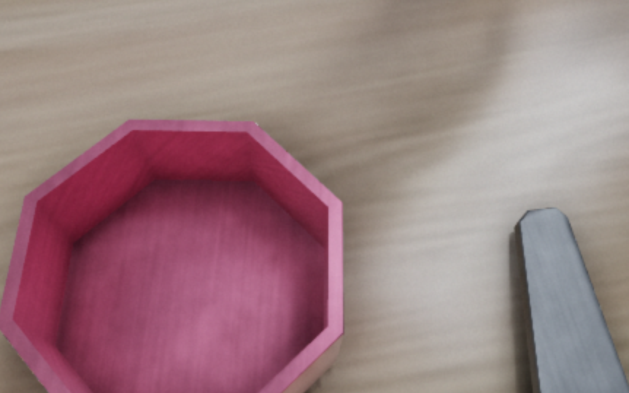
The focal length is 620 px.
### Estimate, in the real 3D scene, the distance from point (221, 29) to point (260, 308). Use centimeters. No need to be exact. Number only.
9

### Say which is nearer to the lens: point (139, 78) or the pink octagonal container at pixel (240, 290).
pink octagonal container at pixel (240, 290)

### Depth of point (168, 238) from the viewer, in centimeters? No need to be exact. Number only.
15

